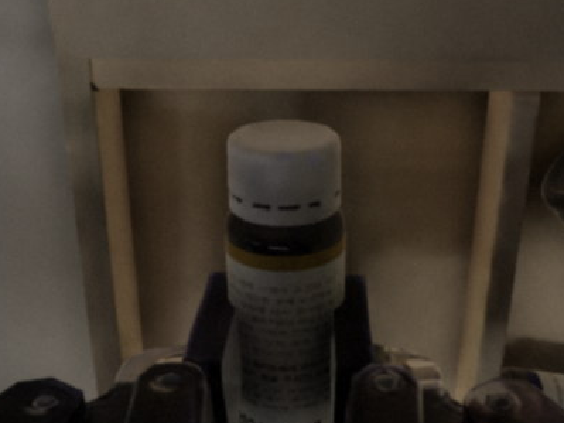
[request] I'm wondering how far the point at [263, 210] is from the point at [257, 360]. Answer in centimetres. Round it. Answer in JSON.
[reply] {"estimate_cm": 3}
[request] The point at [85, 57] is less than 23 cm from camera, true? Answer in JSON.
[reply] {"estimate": true}
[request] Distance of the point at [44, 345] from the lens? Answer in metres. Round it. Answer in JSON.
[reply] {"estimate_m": 0.21}
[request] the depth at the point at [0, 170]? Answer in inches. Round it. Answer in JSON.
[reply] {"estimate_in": 7}
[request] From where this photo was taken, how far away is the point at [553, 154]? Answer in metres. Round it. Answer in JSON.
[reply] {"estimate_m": 0.18}
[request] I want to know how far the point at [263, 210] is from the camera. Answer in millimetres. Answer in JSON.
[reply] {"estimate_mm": 142}
